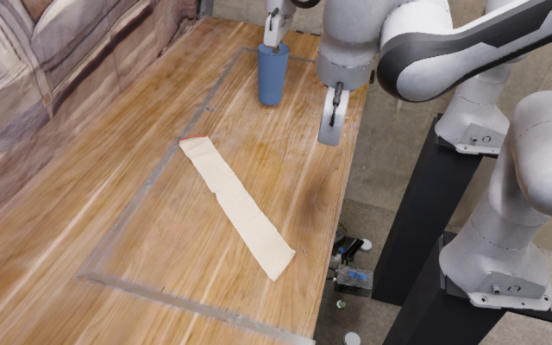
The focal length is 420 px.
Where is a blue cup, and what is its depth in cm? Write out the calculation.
Location: (267, 63)
Opposite edges: (258, 73), (285, 73)
Size in pixels = 285 - 258 = 27 px
Actual size ≈ 7.9 cm
Distance = focal length × actual size / size in pixels = 420 × 7.9 / 27 = 122.9 cm
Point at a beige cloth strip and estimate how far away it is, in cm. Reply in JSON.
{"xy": [260, 245], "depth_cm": 90.4}
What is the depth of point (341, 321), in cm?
172.4
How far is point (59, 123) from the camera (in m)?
1.039
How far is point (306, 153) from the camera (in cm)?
114.2
